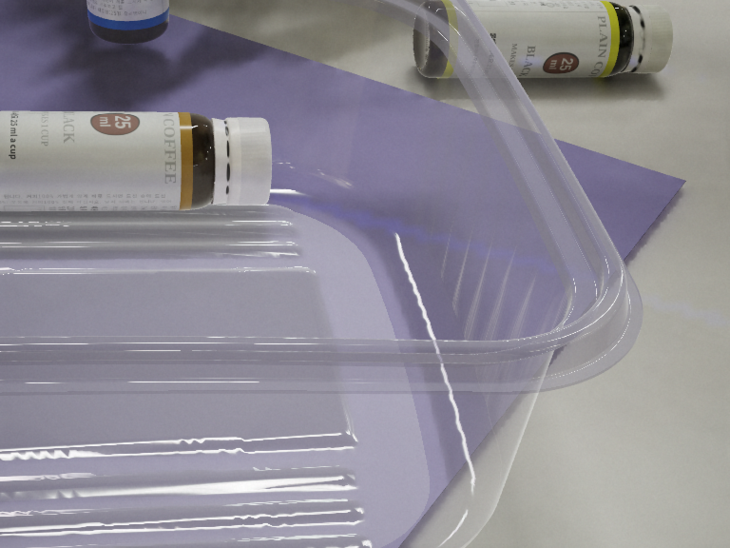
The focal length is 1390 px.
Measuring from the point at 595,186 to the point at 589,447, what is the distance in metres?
0.11

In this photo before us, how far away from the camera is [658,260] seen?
1.165ft

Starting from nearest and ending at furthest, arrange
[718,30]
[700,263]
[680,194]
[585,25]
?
[700,263] → [680,194] → [585,25] → [718,30]

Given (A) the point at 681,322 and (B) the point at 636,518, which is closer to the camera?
(B) the point at 636,518

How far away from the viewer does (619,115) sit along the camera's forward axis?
1.391 ft

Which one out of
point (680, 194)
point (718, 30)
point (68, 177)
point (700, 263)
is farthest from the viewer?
point (718, 30)

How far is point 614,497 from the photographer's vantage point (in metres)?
0.28

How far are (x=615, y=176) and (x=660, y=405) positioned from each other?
0.10 metres

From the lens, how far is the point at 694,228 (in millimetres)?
370

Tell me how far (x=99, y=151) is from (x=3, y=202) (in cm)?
2.6

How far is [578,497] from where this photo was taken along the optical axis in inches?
10.87

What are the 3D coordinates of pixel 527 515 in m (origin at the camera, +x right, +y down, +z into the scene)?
(0.032, 0.047, 0.270)

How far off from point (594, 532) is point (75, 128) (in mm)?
152

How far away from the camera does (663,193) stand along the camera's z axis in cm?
38.0

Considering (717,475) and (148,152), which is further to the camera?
(148,152)

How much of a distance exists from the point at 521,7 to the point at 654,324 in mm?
136

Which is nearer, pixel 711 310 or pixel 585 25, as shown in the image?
pixel 711 310

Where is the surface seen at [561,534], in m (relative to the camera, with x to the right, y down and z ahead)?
(0.038, 0.050, 0.267)

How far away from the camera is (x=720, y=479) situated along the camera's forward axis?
0.28 metres

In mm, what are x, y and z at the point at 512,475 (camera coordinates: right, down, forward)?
(30, 41, 280)

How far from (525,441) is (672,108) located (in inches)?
7.01

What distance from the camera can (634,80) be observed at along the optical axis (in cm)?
44.7

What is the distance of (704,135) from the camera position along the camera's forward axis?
1.372 feet
